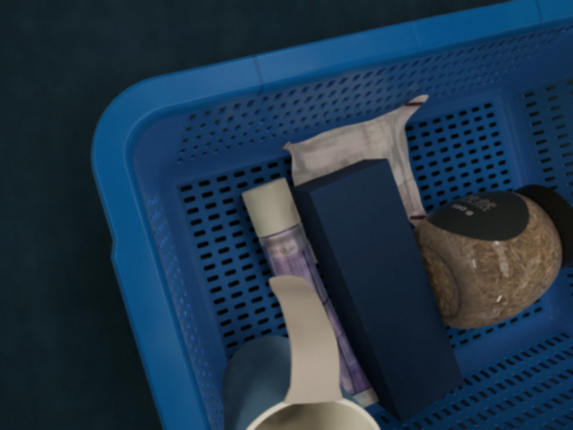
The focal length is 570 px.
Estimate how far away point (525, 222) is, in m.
0.350
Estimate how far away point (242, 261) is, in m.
0.370
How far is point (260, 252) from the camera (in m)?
0.380
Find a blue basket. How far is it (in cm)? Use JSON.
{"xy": [526, 62], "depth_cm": 40.0}
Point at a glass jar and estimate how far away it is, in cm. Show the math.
Pixel: (471, 270)
Edge pixels: (472, 193), (514, 316)
Apparent size = sqrt((514 - 472)**2 + (316 - 193)**2) = 130 px
Actual size ~ 8.1 cm
Depth = focal length * actual size / apparent size = 570 * 8.1 / 130 = 35.5 cm
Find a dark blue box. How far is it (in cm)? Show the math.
Pixel: (411, 331)
Edge pixels: (337, 170), (423, 409)
Apparent size = sqrt((423 - 337)**2 + (409 - 170)**2) = 254 px
Actual size ~ 16.6 cm
Depth = focal length * actual size / apparent size = 570 * 16.6 / 254 = 37.3 cm
